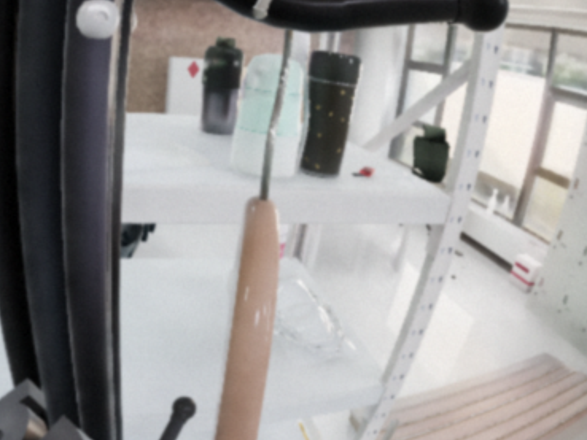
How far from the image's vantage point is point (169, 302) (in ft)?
3.327

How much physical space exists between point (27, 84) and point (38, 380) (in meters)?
0.125

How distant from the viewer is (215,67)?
81.4 cm

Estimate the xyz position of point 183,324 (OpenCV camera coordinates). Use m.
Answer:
(-0.248, 0.243, 0.944)

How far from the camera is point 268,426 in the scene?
119.7cm

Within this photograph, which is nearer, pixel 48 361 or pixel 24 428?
pixel 24 428

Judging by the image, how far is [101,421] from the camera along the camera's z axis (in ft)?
0.452

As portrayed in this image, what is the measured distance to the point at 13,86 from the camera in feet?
0.346

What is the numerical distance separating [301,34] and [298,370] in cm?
65.4

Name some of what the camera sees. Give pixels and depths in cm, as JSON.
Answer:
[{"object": "dark bottle", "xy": [218, 107], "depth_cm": 84.5}]

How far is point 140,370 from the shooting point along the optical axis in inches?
30.43

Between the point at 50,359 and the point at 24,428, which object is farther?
the point at 50,359

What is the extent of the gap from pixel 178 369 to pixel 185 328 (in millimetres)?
142

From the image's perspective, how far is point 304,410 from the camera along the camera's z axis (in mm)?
800

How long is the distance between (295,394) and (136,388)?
31.0 centimetres

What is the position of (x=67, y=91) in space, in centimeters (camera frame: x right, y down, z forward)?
(-5.5, -3.3, 9.3)

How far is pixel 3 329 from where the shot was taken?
132 mm
